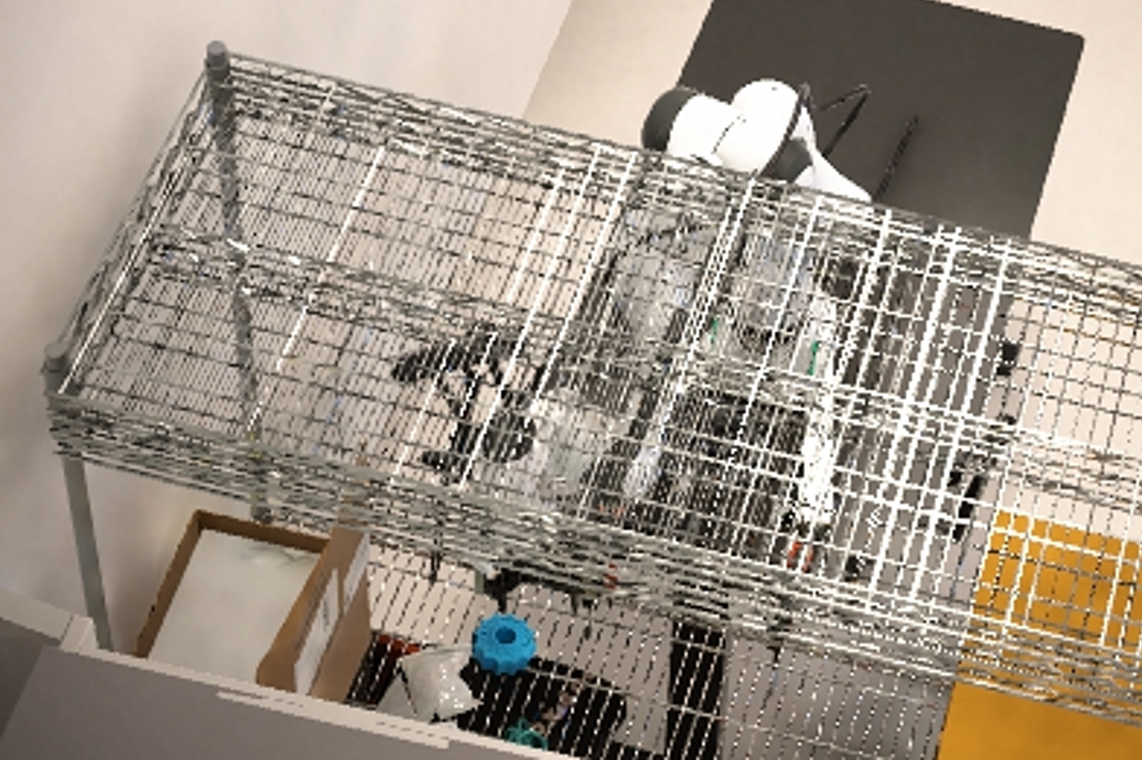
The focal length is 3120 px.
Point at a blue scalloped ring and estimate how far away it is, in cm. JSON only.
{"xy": [505, 650], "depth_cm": 411.9}
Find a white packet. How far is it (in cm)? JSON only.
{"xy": [441, 679], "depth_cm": 408.2}
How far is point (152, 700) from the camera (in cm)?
239.7
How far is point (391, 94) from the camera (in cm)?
361.7
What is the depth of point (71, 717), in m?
2.38
